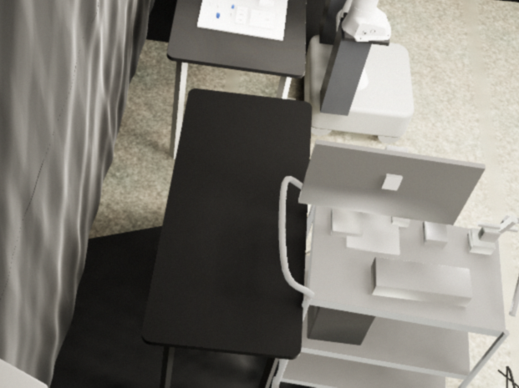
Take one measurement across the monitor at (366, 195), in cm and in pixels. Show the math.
Real size ≈ 57.3 cm
Edge pixels: (303, 183), (459, 215)
Apparent size = √((459 - 303)² + (215 - 183)²) = 159 px
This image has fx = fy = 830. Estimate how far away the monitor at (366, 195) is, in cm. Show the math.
Distance from the camera = focal length × real size / apparent size = 830 × 57.3 / 159 = 299.1 cm
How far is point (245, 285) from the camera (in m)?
2.930
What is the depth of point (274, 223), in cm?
310.5
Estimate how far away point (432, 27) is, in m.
4.983
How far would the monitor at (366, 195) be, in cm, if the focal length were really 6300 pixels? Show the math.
Distance from the camera = focal length × real size / apparent size = 6300 × 57.3 / 159 = 2270.4 cm
